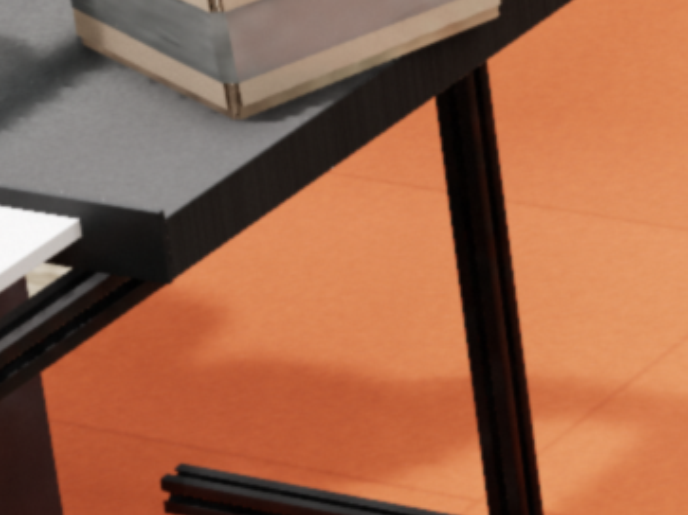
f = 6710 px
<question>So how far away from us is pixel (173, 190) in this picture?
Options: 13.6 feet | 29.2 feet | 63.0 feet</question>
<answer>13.6 feet</answer>
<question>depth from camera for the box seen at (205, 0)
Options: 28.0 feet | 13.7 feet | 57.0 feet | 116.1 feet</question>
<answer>13.7 feet</answer>
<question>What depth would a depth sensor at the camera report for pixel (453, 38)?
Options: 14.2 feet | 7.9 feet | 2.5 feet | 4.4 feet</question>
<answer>14.2 feet</answer>
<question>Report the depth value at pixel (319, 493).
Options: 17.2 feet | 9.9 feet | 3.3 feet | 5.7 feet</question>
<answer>17.2 feet</answer>
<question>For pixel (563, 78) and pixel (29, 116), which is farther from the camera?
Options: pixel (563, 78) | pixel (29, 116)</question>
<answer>pixel (563, 78)</answer>
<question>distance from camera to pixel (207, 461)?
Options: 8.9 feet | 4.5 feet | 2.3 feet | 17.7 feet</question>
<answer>17.7 feet</answer>
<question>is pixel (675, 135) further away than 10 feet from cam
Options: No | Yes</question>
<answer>Yes</answer>
